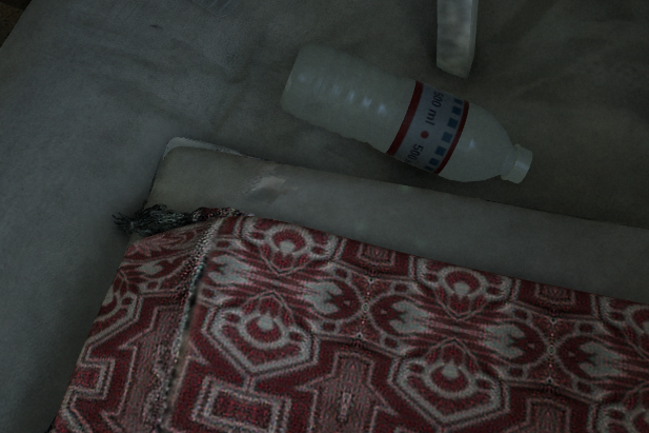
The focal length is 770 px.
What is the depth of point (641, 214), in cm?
59.0
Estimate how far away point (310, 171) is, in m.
0.58
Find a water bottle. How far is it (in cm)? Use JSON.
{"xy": [462, 141], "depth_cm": 59.0}
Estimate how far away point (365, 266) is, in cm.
47.6
